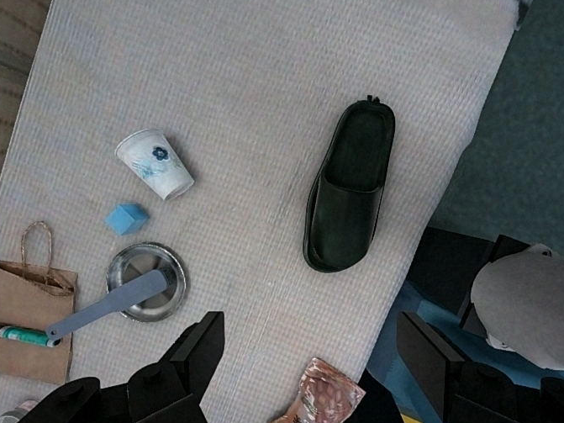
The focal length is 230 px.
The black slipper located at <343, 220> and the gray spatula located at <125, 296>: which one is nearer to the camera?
The black slipper.

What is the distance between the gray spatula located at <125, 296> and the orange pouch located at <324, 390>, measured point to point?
Approximately 360 mm.

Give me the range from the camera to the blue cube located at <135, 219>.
Approximately 381 mm.

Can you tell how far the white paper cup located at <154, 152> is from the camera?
Approximately 345 mm.

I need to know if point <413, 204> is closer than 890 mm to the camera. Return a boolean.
True

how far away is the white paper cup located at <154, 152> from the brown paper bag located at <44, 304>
Approximately 346 mm.

